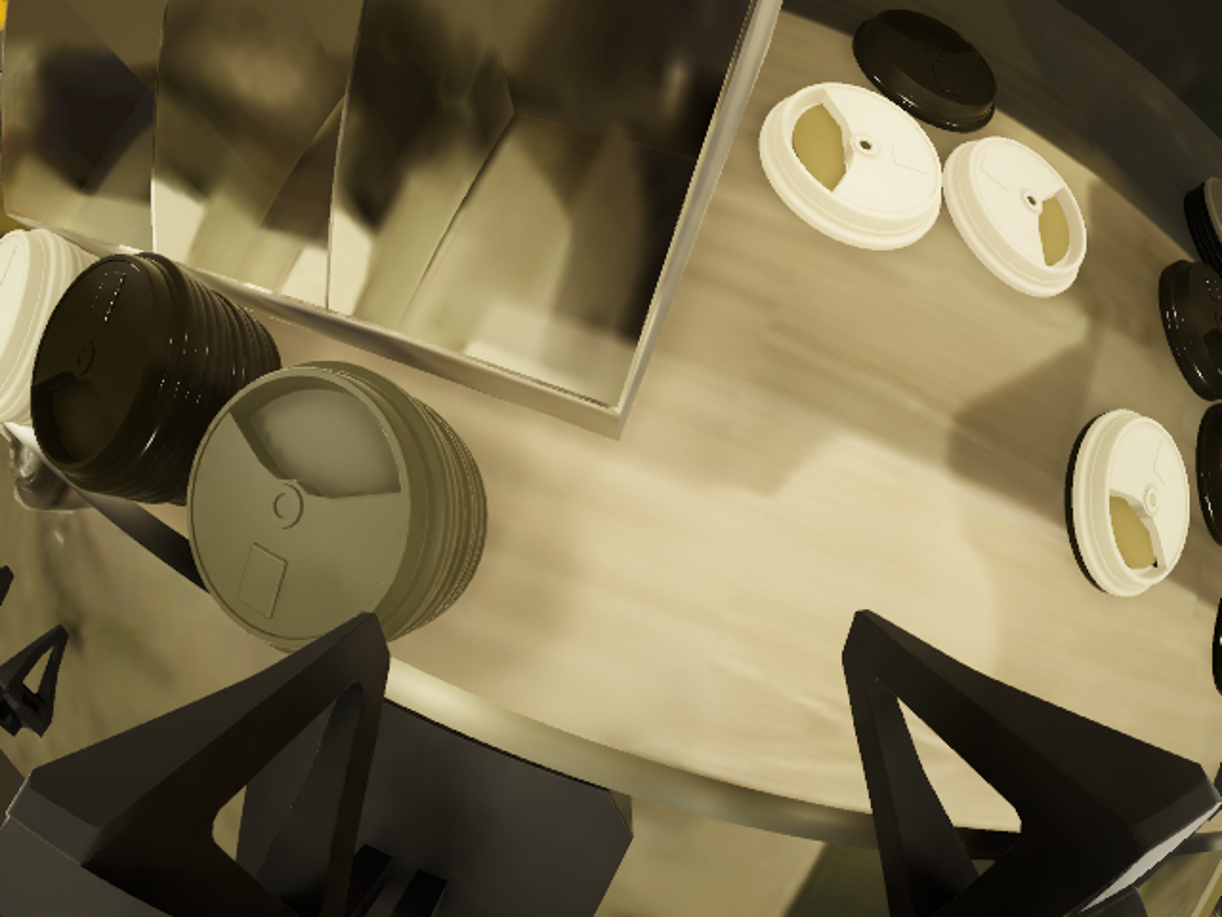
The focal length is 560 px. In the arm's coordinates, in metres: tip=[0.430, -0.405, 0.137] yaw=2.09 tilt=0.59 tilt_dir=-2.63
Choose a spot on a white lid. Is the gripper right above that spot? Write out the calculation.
White lid: pixel (1114, 472)
Where the gripper would land: (614, 593)
Gap right in the image: about 0.227 m
Gap up in the image: about 0.038 m
Image right, in the arm's axes = (cos(yaw), sin(yaw)) = (cos(2.09), sin(2.09)) = (-0.496, 0.868)
Image up, in the arm's axes = (-sin(yaw), cos(yaw)) = (-0.868, -0.496)
Move = gap right * image right + gap up * image up = 0.227 * (-0.496, 0.868) + 0.038 * (-0.868, -0.496) = (-0.146, 0.178) m
Goal = tip + move = (0.430, -0.405) + (-0.146, 0.178) = (0.284, -0.227) m
Length of the move = sqrt((-0.146)^2 + 0.178^2) = 0.230 m
Lined up (within 0.02 m)? 0.230 >= 0.02, so no
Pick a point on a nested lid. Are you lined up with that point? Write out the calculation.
Nested lid: pixel (327, 444)
Where the gripper would land: (614, 593)
Gap right in the image: about -0.085 m
Gap up in the image: about 0.046 m
Image right, in the arm's axes = (cos(yaw), sin(yaw)) = (cos(2.09), sin(2.09)) = (-0.496, 0.868)
Image up, in the arm's axes = (-sin(yaw), cos(yaw)) = (-0.868, -0.496)
Move = gap right * image right + gap up * image up = -0.085 * (-0.496, 0.868) + 0.046 * (-0.868, -0.496) = (0.002, -0.097) m
Goal = tip + move = (0.430, -0.405) + (0.002, -0.097) = (0.432, -0.502) m
Length of the move = sqrt(0.002^2 + (-0.097)^2) = 0.097 m
Lined up (within 0.02 m)? 0.097 >= 0.02, so no
